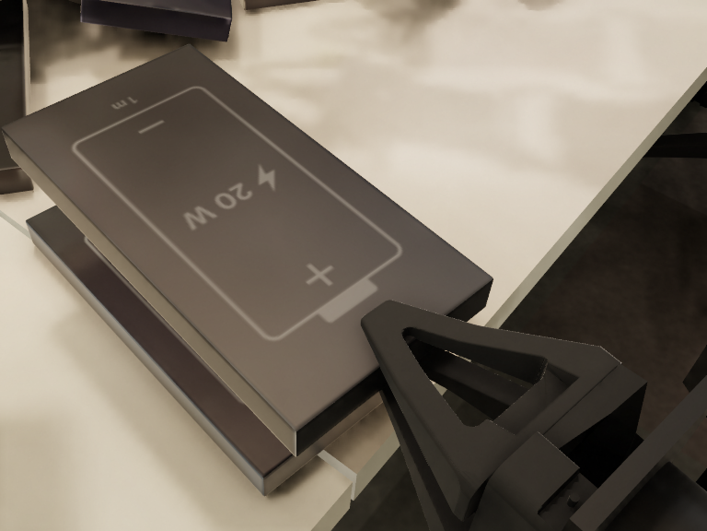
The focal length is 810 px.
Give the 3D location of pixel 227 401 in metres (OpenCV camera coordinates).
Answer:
(-0.053, 0.057, 0.341)

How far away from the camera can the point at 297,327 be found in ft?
0.900

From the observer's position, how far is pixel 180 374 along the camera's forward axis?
34.8 centimetres

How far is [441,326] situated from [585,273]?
1.177m

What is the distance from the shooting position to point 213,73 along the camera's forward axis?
0.363 meters

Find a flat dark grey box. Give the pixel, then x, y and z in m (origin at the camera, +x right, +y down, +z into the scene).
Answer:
(191, 141), at (-0.067, -0.051, 0.333)

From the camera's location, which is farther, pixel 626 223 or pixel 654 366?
pixel 626 223

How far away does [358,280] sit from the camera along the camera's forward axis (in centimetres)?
28.9

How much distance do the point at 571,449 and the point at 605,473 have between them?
0.025 metres

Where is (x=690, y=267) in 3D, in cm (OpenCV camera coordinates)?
(58.8, 0.4, 141.0)

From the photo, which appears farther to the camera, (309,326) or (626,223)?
(626,223)

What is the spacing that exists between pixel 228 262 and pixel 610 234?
1269mm

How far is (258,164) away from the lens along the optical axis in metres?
0.326

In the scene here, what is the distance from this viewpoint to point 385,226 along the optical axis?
30.7 centimetres

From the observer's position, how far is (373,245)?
300 mm

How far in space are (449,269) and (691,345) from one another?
113.1 centimetres

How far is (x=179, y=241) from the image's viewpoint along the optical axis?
297mm
